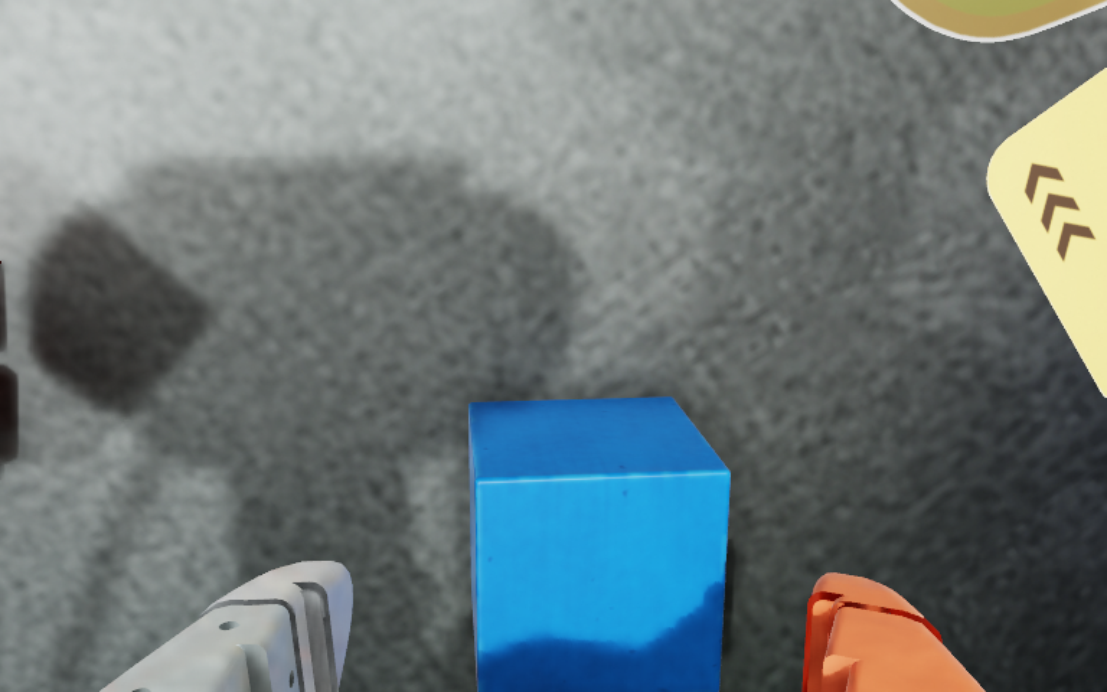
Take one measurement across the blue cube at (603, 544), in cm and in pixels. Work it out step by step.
Physical size ≈ 3.0 cm
Edges: (469, 544), (726, 544)
Apparent size = 726 - 469 = 257 px
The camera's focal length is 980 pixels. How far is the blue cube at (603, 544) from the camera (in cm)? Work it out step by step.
Distance from the camera = focal length * physical size / apparent size = 980 * 3.0 / 257 = 11.4 cm
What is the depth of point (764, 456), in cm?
14.4
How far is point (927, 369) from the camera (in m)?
0.14
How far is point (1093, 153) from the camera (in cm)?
13.8
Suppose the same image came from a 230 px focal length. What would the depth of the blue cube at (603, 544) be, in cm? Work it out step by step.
Distance from the camera = focal length * physical size / apparent size = 230 * 3.0 / 257 = 2.7 cm
